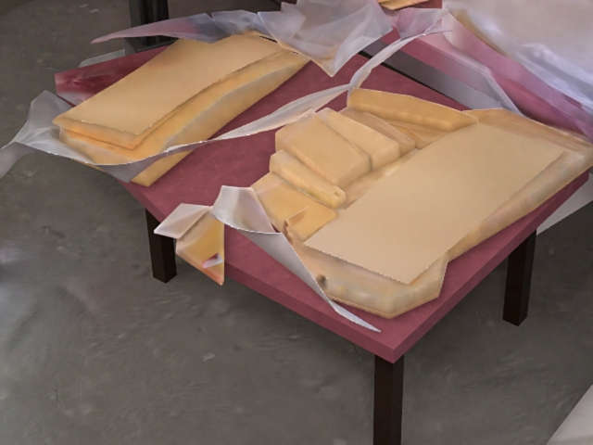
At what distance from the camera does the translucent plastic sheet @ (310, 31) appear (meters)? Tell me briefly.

3.64 metres from the camera.

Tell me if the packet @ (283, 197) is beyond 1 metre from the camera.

yes

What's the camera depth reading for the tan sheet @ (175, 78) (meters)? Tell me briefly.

3.48 metres.

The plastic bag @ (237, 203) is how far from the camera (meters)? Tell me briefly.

It's about 3.02 metres away.

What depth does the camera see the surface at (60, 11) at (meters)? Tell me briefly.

Approximately 5.02 metres.

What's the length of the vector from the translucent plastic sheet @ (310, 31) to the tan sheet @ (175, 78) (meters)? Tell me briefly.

That's roughly 0.43 metres.

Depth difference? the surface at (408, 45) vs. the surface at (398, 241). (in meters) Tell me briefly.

The surface at (408, 45) is farther by 0.69 metres.

